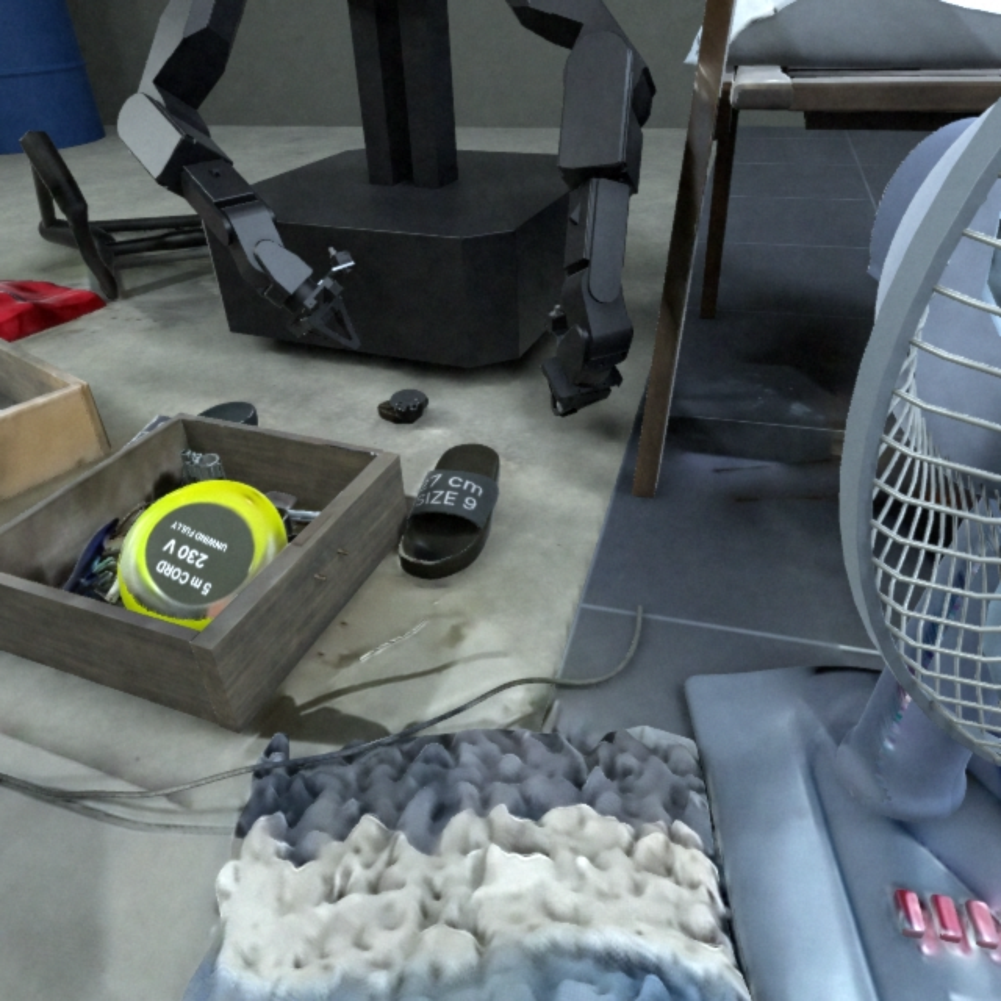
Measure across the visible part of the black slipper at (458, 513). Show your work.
Actual span ≈ 9.6 cm
Edge pixels: (416, 500), (492, 525)
Apparent span = √((492 − 416)² + (525 − 500)²) = 80 px
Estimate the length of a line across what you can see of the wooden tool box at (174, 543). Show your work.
Actual span ≈ 35.5 cm
Edge pixels: (46, 498), (346, 603)
Apparent span = √((346 − 46)² + (603 − 498)²) = 318 px
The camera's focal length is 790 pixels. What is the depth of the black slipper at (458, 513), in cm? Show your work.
Distance from the camera = focal length × actual span / apparent span = 790 × 9.6 / 80 = 94.8 cm
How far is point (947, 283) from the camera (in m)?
0.335
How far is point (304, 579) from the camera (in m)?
0.779
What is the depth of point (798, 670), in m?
0.687
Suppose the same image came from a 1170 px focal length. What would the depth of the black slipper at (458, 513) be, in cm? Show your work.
Distance from the camera = focal length × actual span / apparent span = 1170 × 9.6 / 80 = 140.4 cm
